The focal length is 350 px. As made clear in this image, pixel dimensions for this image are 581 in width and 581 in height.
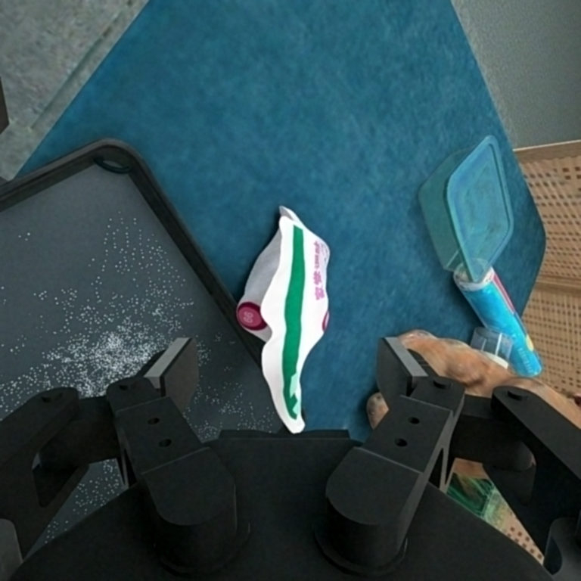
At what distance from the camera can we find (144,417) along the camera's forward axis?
79 millimetres

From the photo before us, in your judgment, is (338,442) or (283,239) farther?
(283,239)

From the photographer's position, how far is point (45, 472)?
96 millimetres

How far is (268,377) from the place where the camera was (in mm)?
184

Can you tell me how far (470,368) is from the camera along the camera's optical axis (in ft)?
1.211

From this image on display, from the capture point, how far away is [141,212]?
234 millimetres

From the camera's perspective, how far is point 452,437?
0.099 meters

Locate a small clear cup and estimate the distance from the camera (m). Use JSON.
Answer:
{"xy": [484, 341], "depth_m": 0.508}

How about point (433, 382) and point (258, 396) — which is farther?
point (258, 396)

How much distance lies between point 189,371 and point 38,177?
14.2 centimetres

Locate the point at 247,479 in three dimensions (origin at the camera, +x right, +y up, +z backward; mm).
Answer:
(-8, -37, -69)

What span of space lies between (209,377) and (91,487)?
106 millimetres

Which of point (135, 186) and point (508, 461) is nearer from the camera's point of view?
point (508, 461)

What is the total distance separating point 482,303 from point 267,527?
49.5cm

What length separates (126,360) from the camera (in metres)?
0.243

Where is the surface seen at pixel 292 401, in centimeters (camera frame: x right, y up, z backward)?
(0.1, -6.2, -19.7)

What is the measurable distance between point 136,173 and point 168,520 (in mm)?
219

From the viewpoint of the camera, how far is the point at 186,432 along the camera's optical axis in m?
0.074
